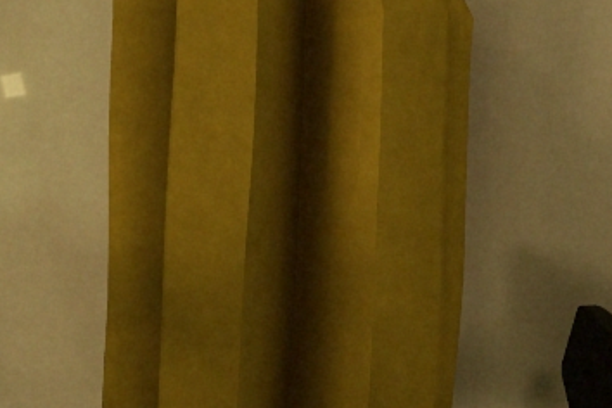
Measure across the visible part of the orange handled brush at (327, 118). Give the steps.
Actual span ≈ 5.4 cm
Edge pixels: (109, 110), (468, 124)
Apparent span = √((468 − 109)² + (124 − 110)²) = 359 px
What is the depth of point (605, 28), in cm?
13.4
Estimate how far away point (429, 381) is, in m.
0.11
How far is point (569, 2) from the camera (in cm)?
13.6
